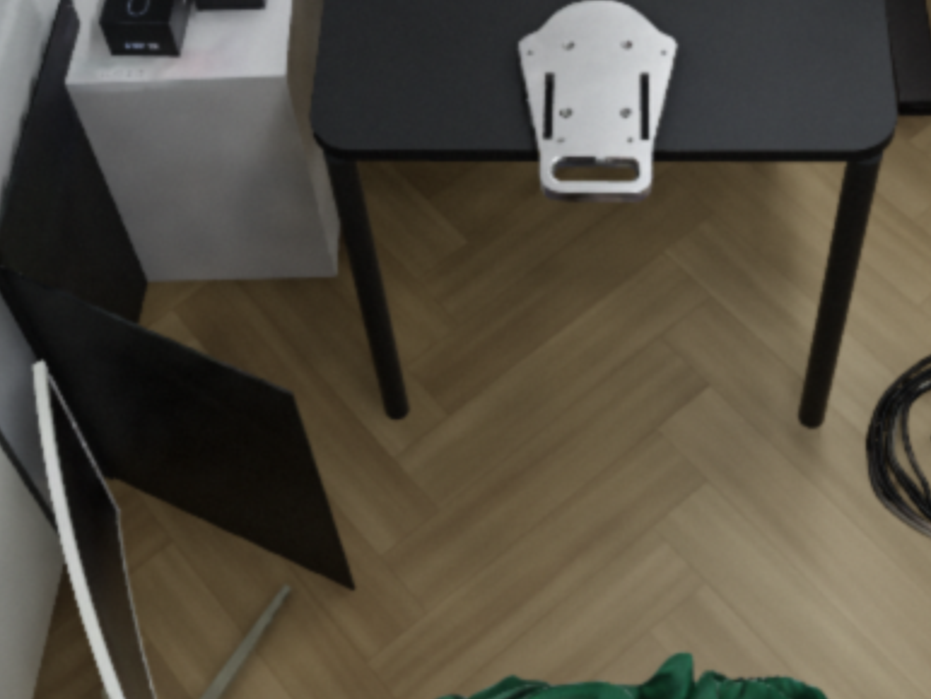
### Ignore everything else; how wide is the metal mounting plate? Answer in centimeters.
16

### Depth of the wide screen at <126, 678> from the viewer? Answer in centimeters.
217

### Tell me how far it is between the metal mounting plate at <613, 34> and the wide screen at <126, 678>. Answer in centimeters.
98

